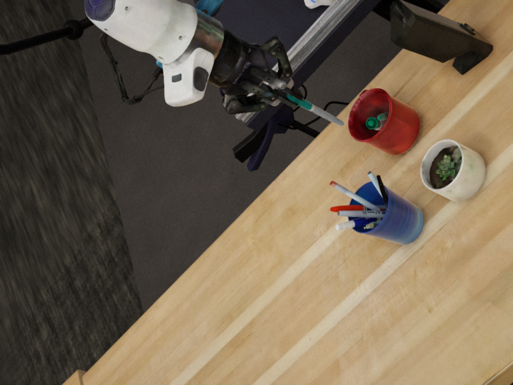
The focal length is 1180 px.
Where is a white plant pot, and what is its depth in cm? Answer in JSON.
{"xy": [459, 178], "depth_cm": 169.8}
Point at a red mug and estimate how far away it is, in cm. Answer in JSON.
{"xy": [392, 141], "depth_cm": 183.3}
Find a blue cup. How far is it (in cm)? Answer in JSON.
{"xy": [402, 216], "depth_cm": 174.8}
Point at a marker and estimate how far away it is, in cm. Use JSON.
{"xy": [319, 113], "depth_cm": 175.4}
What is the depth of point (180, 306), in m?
2.17
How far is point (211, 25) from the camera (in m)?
1.58
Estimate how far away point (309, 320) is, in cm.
190.8
